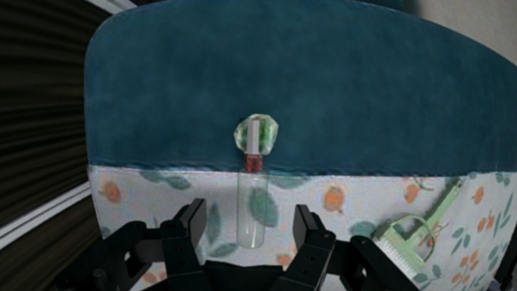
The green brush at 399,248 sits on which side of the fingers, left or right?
right
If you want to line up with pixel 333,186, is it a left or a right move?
right
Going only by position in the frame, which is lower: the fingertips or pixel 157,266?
pixel 157,266
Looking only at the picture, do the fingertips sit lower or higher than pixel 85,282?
higher
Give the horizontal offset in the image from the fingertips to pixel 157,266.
0.116 m left
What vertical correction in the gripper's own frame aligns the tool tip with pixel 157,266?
0.112 m down
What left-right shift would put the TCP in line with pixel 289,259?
0.041 m right
